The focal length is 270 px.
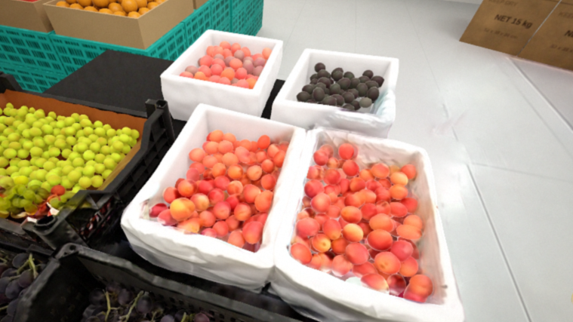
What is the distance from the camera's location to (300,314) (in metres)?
0.478

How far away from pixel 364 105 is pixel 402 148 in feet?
0.648

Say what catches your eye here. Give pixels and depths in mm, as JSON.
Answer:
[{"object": "dark plums", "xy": [324, 89], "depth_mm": 836}, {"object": "apricots", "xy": [243, 200], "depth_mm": 561}]

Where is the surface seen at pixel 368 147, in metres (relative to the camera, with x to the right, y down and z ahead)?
(0.193, -0.031, 0.688)

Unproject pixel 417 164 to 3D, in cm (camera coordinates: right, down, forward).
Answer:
(29.5, 0.9, 66.3)

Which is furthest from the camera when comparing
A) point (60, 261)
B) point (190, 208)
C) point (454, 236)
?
point (454, 236)

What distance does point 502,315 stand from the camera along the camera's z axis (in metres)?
1.278

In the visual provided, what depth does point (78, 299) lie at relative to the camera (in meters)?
0.404

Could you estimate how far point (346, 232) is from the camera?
0.501m

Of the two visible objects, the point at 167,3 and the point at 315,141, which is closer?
the point at 315,141

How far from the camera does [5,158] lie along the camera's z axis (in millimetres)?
562

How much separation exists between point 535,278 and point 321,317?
149.6 cm

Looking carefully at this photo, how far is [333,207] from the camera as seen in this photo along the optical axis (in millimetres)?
560

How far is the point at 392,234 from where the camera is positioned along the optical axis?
0.598m

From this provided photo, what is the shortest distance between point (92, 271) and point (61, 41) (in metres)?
1.358

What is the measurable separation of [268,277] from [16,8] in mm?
1683

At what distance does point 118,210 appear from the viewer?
1.754 feet

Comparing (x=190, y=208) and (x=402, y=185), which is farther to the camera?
(x=402, y=185)
